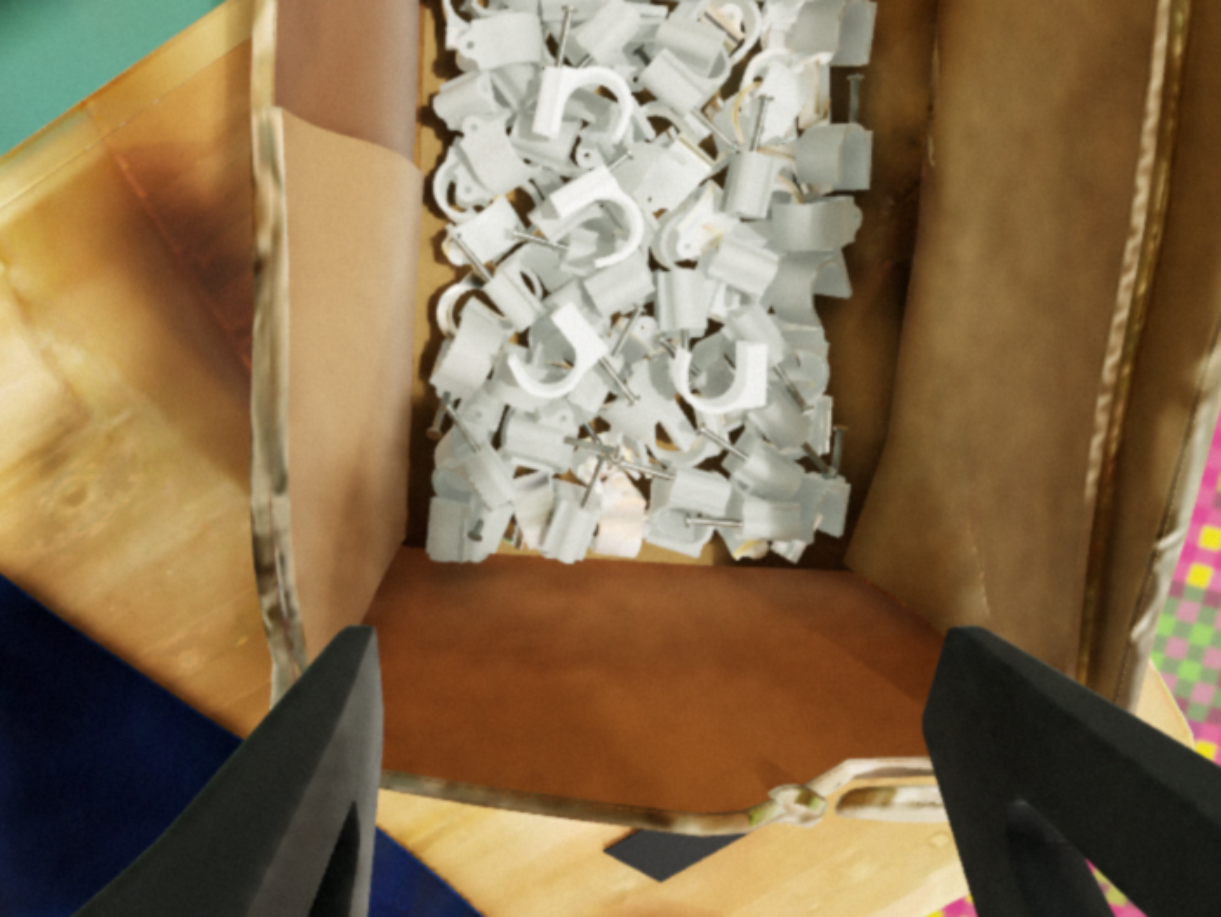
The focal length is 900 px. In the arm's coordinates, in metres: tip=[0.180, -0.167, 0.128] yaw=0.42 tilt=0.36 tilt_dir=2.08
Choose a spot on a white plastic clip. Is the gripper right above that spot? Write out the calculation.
White plastic clip: at (571, 327)
Spot straight below the gripper: (582, 401)
Error right in the picture ≈ -0.004 m
Error up in the picture ≈ 0.023 m
Picture right, in the arm's axes = (cos(yaw), sin(yaw)) = (cos(0.42), sin(0.42)) = (0.913, 0.408)
Picture up, in the arm's axes = (-sin(yaw), cos(yaw)) = (-0.408, 0.913)
Move = error right · picture right + error up · picture up = -0.004 · (0.913, 0.408) + 0.023 · (-0.408, 0.913) = (-0.013, 0.019) m
Target = tip + move = (0.180, -0.167) + (-0.013, 0.019) = (0.167, -0.148) m
Distance to move = √((-0.013)² + 0.019²) = 0.023 m
Lined up (within 0.02 m)? 0.023 ≥ 0.02, so no
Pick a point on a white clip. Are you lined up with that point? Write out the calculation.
White clip: at (590, 190)
Spot straight below the gripper: (582, 401)
Error right in the picture ≈ 0.001 m
Error up in the picture ≈ 0.056 m
Picture right, in the arm's axes = (cos(yaw), sin(yaw)) = (cos(0.42), sin(0.42)) = (0.913, 0.408)
Picture up, in the arm's axes = (-sin(yaw), cos(yaw)) = (-0.408, 0.913)
Move = error right · picture right + error up · picture up = 0.001 · (0.913, 0.408) + 0.056 · (-0.408, 0.913) = (-0.022, 0.052) m
Target = tip + move = (0.180, -0.167) + (-0.022, 0.052) = (0.158, -0.115) m
Distance to move = √((-0.022)² + 0.052²) = 0.056 m
Lined up (within 0.02 m)? 0.056 ≥ 0.02, so no
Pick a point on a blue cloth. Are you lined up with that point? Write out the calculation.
Blue cloth: at (14, 709)
Spot straight below the gripper: (582, 401)
Error right in the picture ≈ -0.168 m
Error up in the picture ≈ -0.094 m
Picture right, in the arm's axes = (cos(yaw), sin(yaw)) = (cos(0.42), sin(0.42)) = (0.913, 0.408)
Picture up, in the arm's axes = (-sin(yaw), cos(yaw)) = (-0.408, 0.913)
Move = error right · picture right + error up · picture up = -0.168 · (0.913, 0.408) + (-0.094) · (-0.408, 0.913) = (-0.115, -0.154) m
Target = tip + move = (0.180, -0.167) + (-0.115, -0.154) = (0.065, -0.321) m
Distance to move = √((-0.115)² + (-0.154)²) = 0.192 m
Lined up (within 0.02 m)? 0.192 ≥ 0.02, so no
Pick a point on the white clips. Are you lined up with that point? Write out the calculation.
White clips: at (658, 46)
Spot straight below the gripper: (582, 401)
Error right in the picture ≈ 0.019 m
Error up in the picture ≈ 0.093 m
Picture right, in the arm's axes = (cos(yaw), sin(yaw)) = (cos(0.42), sin(0.42)) = (0.913, 0.408)
Picture up, in the arm's axes = (-sin(yaw), cos(yaw)) = (-0.408, 0.913)
Move = error right · picture right + error up · picture up = 0.019 · (0.913, 0.408) + 0.093 · (-0.408, 0.913) = (-0.021, 0.093) m
Target = tip + move = (0.180, -0.167) + (-0.021, 0.093) = (0.159, -0.074) m
Distance to move = √((-0.021)² + 0.093²) = 0.095 m
Lined up (within 0.02 m)? 0.095 ≥ 0.02, so no
